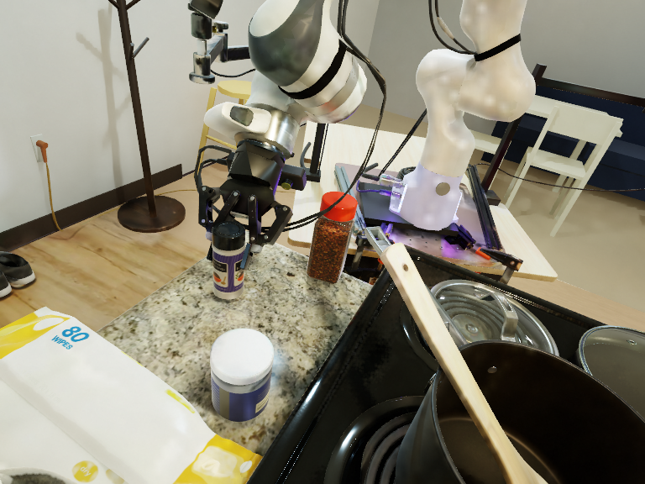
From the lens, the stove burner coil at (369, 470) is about 33.4 cm away.
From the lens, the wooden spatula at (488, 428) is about 28.8 cm away.
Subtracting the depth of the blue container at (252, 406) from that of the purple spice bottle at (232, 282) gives 13.3 cm.
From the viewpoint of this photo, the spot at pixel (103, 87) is 189.2 cm away.
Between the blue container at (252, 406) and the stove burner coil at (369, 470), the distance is 13.9 cm.
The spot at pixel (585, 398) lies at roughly 32.1 cm from the camera.
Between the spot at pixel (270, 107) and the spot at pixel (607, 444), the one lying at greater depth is the spot at pixel (270, 107).
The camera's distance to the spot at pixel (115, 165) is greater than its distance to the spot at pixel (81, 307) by 54.7 cm.
